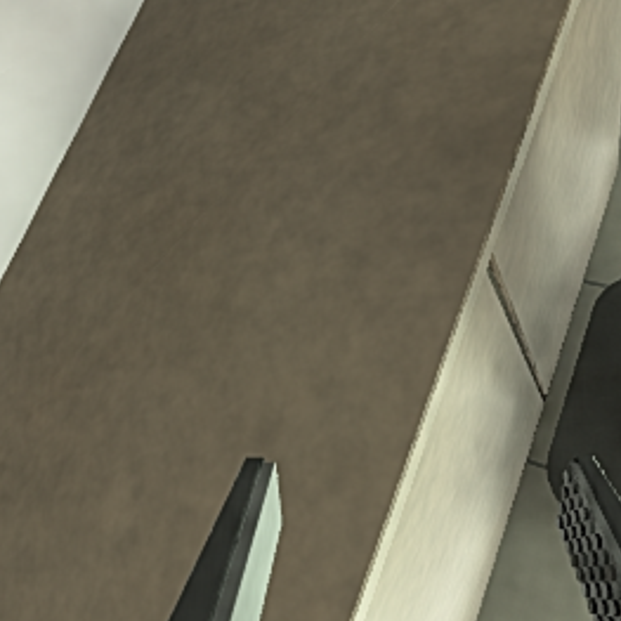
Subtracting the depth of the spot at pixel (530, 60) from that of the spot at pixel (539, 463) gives 0.609 m.
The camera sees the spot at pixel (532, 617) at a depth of 0.953 m.
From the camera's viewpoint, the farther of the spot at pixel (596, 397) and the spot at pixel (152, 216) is the spot at pixel (596, 397).
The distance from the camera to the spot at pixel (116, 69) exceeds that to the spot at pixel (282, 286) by 0.207 m.
